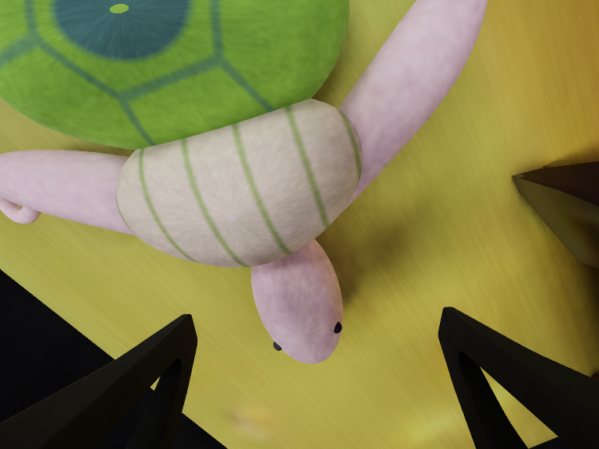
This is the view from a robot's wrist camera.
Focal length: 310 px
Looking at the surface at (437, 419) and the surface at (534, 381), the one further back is the surface at (437, 419).
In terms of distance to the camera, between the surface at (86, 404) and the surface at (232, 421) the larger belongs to the surface at (232, 421).
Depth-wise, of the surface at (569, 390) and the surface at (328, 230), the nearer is the surface at (569, 390).
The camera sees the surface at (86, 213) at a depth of 16 cm.
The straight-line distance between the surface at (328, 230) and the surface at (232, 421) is 25 cm.
